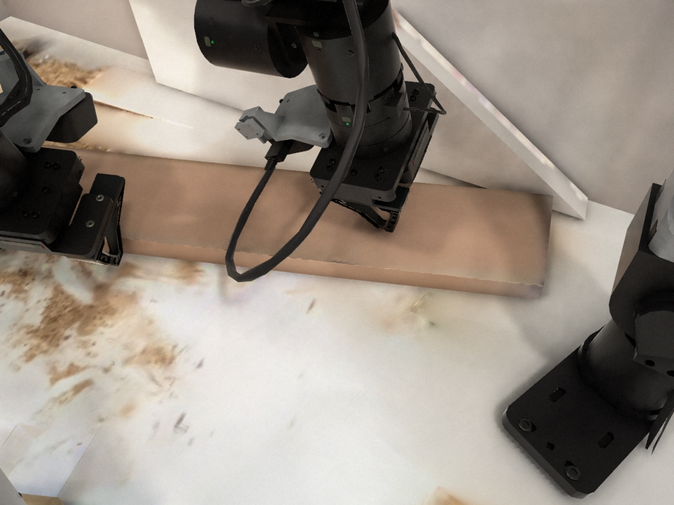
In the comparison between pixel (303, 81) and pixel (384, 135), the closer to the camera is pixel (384, 135).
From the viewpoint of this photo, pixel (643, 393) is 35.1 centimetres away.
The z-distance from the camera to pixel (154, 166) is 49.4 centimetres.
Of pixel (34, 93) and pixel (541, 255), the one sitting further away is pixel (541, 255).
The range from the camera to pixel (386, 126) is 35.4 centimetres.
